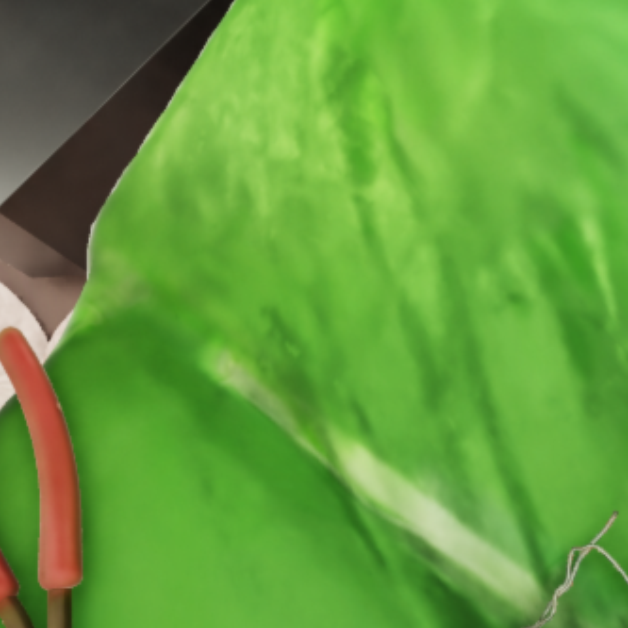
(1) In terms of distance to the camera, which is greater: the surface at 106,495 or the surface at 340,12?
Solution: surface at 340,12
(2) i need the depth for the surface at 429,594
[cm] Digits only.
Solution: 28
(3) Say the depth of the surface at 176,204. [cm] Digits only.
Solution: 35
